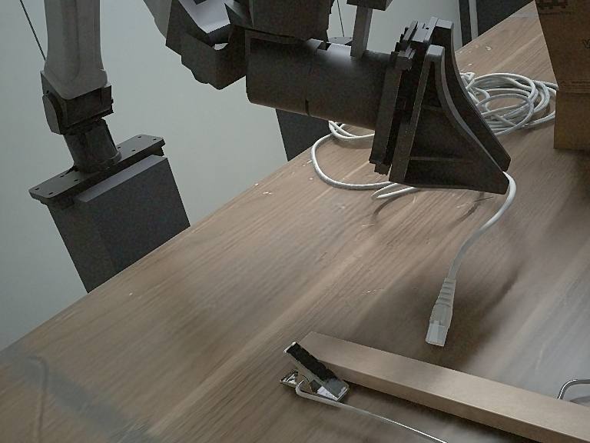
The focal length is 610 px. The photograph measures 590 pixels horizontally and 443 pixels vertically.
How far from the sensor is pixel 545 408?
1.161 ft

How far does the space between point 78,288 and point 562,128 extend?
1268 millimetres

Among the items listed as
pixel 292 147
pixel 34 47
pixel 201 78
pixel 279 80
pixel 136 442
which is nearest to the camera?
pixel 136 442

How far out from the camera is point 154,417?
0.434 meters

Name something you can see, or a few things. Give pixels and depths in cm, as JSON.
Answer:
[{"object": "wooden bar", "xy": [422, 384], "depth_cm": 38.7}, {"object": "white ethernet cable", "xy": [486, 84], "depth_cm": 84.1}]

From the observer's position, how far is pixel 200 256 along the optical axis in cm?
61.9

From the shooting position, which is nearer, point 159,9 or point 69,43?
point 159,9

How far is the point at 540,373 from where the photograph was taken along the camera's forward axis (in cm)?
39.4

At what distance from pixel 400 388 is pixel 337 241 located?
0.711 ft

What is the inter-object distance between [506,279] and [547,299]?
0.038m

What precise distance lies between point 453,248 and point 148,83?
1244mm

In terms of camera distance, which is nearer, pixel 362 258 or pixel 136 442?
pixel 136 442

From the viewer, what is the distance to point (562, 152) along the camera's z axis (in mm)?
646

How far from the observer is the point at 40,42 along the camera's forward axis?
1.374 metres

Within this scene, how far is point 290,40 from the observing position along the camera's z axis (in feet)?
1.429

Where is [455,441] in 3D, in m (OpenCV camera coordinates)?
(0.095, 0.131, 0.363)

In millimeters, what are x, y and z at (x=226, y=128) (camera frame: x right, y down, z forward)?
(-205, -275, 1820)

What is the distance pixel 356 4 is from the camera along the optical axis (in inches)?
15.20
